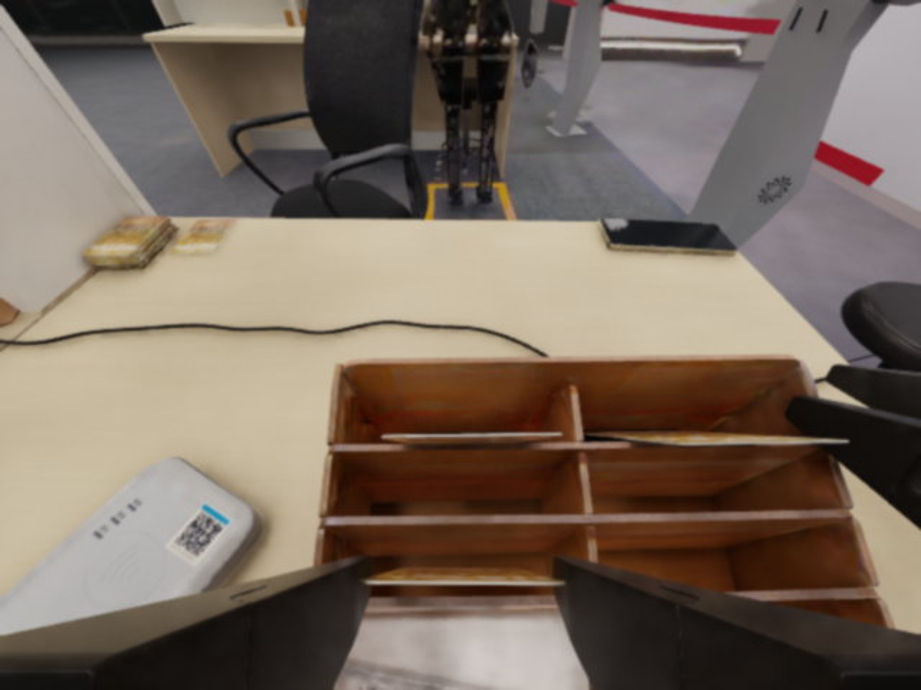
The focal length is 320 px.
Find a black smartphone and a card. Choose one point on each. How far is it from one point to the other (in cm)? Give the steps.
Black smartphone: pixel (652, 240), depth ≈ 41.7 cm
Card: pixel (436, 582), depth ≈ 8.2 cm
Gap in the image plane ≈ 32.3 cm
Depth gap = 41.7 - 8.2 = 33.5 cm
Distance = sqrt(gap in the image plane^2 + depth gap^2) = sqrt(32.3^2 + 33.5^2) = 46.5 cm
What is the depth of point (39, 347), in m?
0.306
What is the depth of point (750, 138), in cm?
104.1
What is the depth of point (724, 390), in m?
0.150
